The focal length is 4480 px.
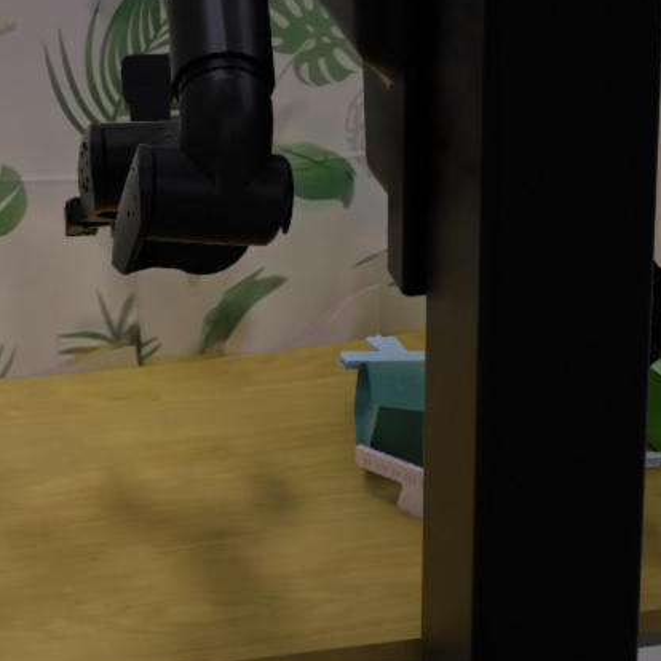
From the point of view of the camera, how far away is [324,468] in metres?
4.301

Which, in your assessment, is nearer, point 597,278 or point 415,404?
point 597,278

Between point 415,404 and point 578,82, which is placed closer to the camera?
point 578,82

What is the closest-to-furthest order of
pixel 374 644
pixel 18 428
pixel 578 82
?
pixel 578 82 → pixel 374 644 → pixel 18 428

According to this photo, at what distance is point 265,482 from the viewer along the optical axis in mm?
4275

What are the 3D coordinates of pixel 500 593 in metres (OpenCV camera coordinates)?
(0.143, 0.221, 3.770)

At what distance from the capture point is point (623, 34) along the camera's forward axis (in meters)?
3.565

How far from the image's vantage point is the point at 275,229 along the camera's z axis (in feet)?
11.864

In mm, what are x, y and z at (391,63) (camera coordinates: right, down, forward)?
(51, -223, 3730)

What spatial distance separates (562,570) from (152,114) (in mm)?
590

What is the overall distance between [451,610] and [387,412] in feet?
1.392

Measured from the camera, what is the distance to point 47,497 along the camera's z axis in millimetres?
4246

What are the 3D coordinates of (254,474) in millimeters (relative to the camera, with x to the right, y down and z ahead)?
(-73, 138, 4289)

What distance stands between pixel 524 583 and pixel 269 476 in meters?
0.565

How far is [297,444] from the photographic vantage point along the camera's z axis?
434.5 centimetres

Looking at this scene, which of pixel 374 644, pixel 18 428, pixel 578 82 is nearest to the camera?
pixel 578 82

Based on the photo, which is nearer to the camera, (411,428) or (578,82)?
(578,82)

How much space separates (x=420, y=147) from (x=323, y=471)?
0.615 meters

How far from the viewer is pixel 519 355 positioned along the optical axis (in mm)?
3672

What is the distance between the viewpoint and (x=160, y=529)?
165.05 inches

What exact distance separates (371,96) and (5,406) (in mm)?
703

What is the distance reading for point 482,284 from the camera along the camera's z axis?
364.1 cm

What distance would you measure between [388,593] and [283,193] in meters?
0.600
